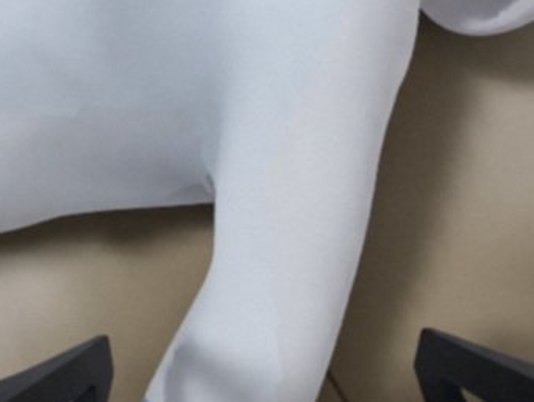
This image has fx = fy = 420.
The distance between the lens and the surface at (266, 172) is 4.7 inches.
The distance from the fingertips to the surface at (128, 155) is 2.7 inches.
For a straight-on approach to the surface at (266, 172), shift the end effector 0.0 inches to the right and 1.9 inches up.
